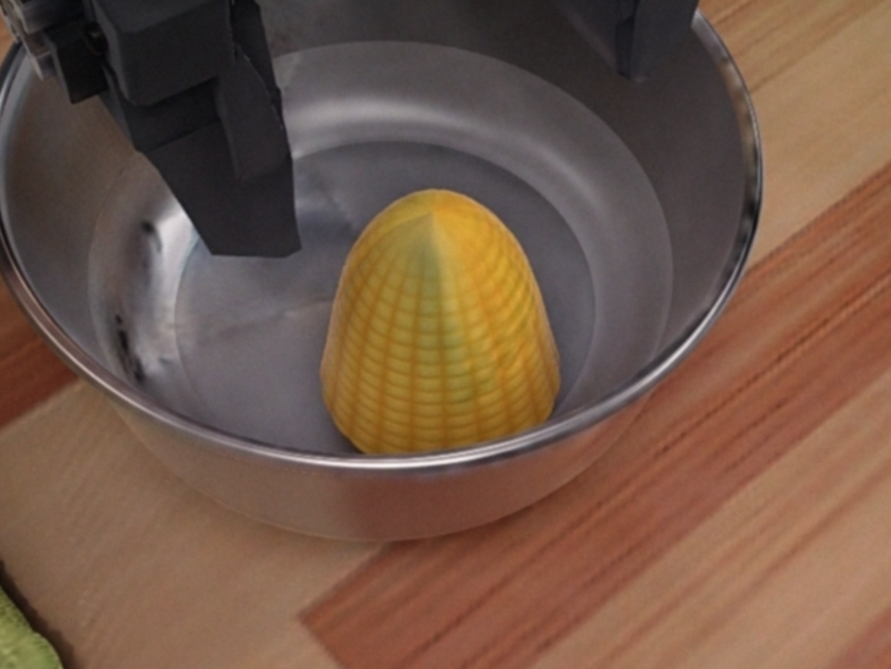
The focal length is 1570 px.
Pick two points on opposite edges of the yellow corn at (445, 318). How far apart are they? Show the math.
Physical size ≈ 3.8 cm
Edges: (323, 355), (538, 290)
Size in the image = √((538 − 323)² + (355 − 290)²) = 225 px
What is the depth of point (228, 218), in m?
0.185
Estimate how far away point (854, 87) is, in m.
0.305
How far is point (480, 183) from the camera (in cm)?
28.9
